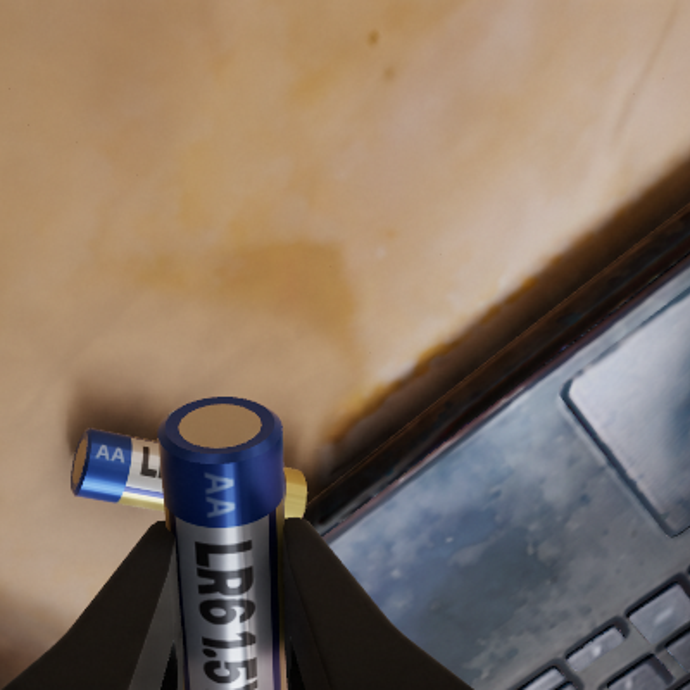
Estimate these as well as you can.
Robot, how far forward along the tool axis is the aa battery at (x=94, y=468) from your fingertips, in mm? Number only. -> 61
Do we move right or left to line up with the aa battery at (x=94, y=468)? -> left
